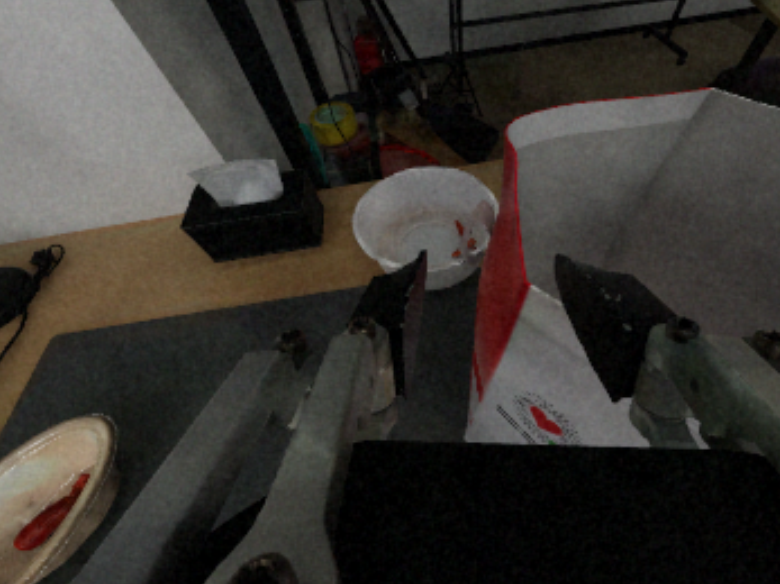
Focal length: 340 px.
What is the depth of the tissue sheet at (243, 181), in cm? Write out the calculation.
True size: about 12.5 cm
Edge pixels: (202, 188), (278, 176)
Size in pixels = sqrt((278 - 202)^2 + (188 - 176)^2) = 77 px
Depth = focal length * true size / size in pixels = 340 * 12.5 / 77 = 55.2 cm
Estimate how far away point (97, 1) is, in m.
0.45
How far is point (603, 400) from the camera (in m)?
0.17
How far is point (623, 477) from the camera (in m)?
0.04
